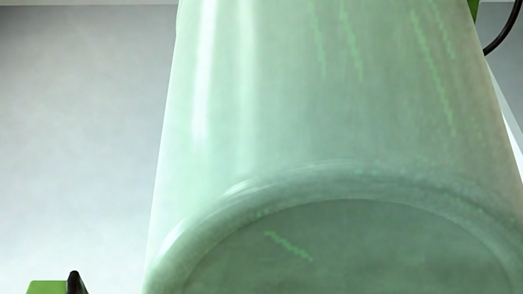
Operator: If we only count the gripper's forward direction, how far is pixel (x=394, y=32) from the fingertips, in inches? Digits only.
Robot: 1.0
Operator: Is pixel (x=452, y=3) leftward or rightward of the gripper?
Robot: right
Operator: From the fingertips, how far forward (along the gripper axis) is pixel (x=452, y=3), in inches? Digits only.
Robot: 2.2
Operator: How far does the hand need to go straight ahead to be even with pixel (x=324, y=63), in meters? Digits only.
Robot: 0.014
